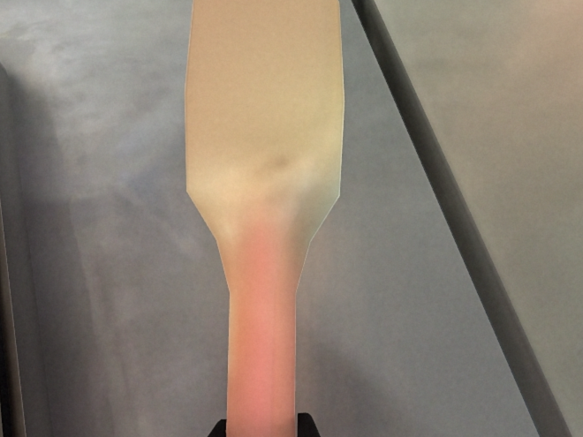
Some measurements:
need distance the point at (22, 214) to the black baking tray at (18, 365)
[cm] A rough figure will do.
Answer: Approximately 8 centimetres.
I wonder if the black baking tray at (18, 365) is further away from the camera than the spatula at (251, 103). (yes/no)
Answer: Yes
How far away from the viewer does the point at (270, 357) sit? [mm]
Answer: About 86 millimetres from the camera.
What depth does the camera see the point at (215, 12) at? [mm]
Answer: It's roughly 115 millimetres from the lens.
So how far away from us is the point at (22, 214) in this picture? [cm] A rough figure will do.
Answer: The camera is 18 centimetres from the point at (22, 214).
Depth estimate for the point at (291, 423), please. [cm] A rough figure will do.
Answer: Its depth is about 8 centimetres.
